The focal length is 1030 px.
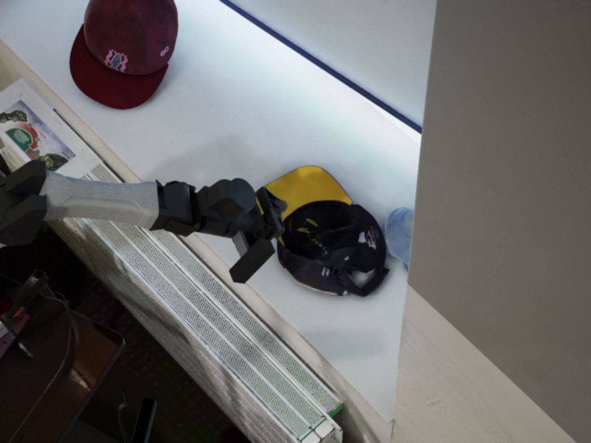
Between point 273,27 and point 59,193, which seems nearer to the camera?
point 59,193

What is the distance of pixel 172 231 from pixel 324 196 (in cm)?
36.1

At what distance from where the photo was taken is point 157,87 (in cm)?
206.7

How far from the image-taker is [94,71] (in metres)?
2.043

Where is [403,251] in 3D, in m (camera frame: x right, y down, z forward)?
(0.192, 0.053, 1.833)

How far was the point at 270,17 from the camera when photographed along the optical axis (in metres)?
2.045

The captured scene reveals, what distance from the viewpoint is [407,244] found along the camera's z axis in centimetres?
182.6

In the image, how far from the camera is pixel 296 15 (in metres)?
1.959

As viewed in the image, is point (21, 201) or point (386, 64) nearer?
point (21, 201)

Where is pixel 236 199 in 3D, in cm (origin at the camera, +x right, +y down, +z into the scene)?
(-9.6, -3.5, 166.4)

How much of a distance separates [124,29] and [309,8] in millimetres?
351

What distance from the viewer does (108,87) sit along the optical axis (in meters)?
2.053

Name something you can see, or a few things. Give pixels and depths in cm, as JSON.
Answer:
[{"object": "dark red cap", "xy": [100, 60], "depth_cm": 203.1}, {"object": "cord", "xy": [64, 303], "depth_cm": 190.2}, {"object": "black cap", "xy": [309, 236], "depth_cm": 191.6}]

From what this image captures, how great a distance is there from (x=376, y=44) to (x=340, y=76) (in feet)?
0.651

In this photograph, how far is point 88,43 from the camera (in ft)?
6.600

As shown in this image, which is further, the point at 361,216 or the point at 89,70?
the point at 89,70

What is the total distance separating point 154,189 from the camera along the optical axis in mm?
1659

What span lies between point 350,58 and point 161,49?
1.232 feet
